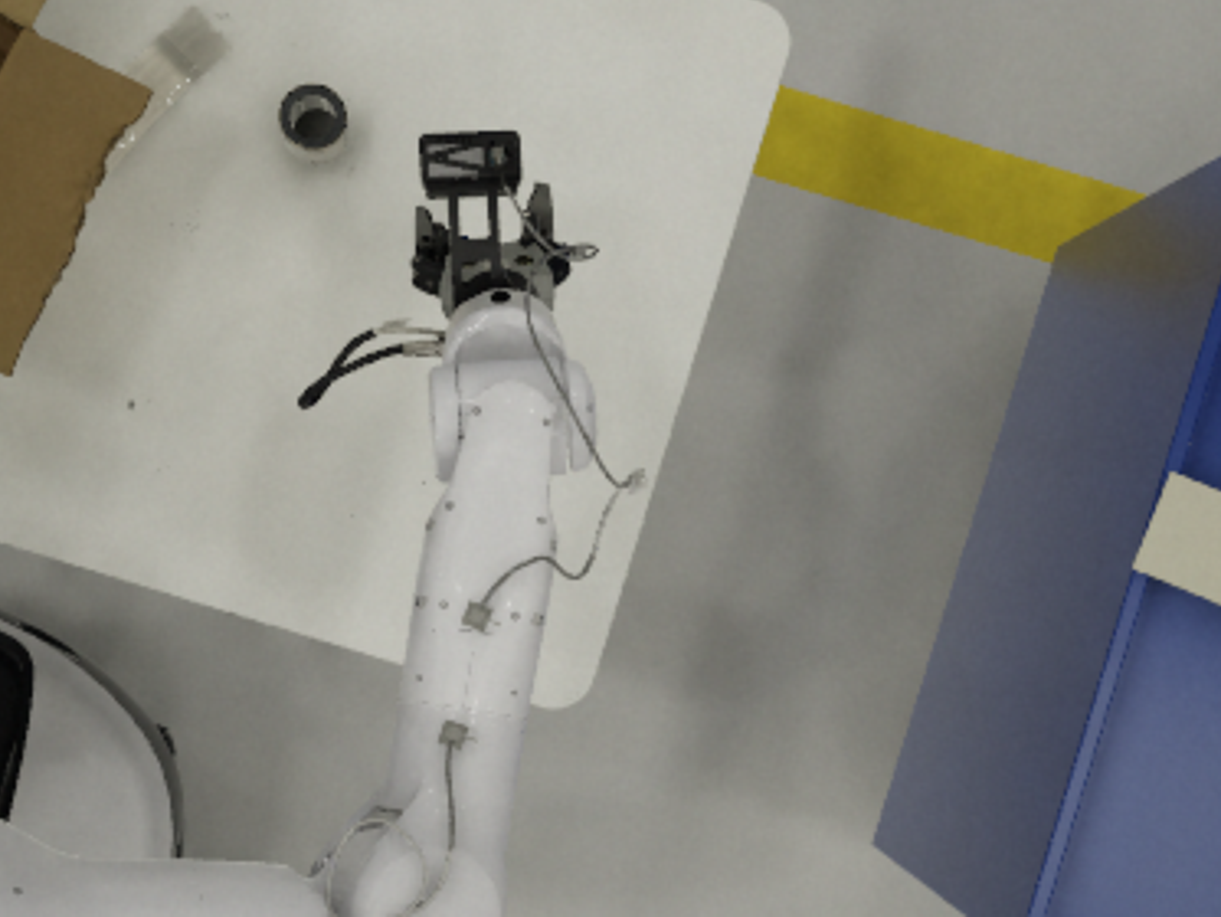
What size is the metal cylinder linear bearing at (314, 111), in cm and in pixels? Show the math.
True size ≈ 6.3 cm
Endpoints: (314, 82), (314, 162)
Apparent size = 162 − 82 = 80 px
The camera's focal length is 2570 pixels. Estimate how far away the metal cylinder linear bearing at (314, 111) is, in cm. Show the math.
Depth = focal length × true size / apparent size = 2570 × 6.3 / 80 = 202.4 cm
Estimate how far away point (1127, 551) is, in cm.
198.5
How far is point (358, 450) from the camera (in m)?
2.02
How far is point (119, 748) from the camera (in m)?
2.39
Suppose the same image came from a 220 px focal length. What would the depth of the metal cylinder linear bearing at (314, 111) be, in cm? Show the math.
Depth = focal length × true size / apparent size = 220 × 6.3 / 80 = 17.3 cm
